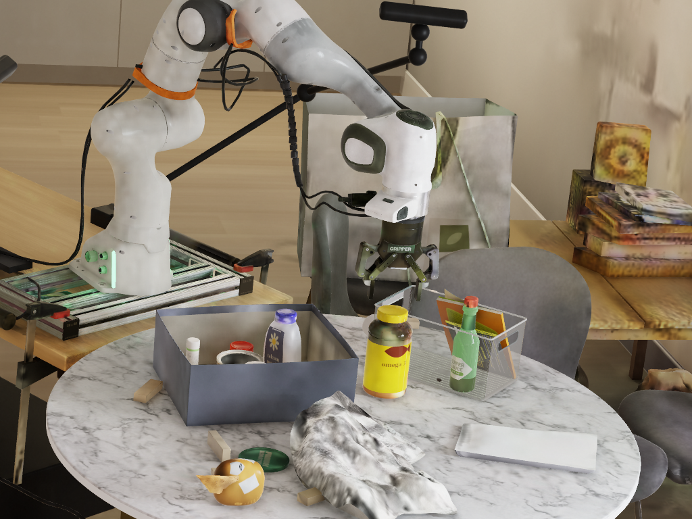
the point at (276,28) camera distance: 3.79 m.
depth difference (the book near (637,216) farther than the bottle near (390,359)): 1.60 m.
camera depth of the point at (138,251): 4.16 m.
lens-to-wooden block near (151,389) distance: 3.74 m.
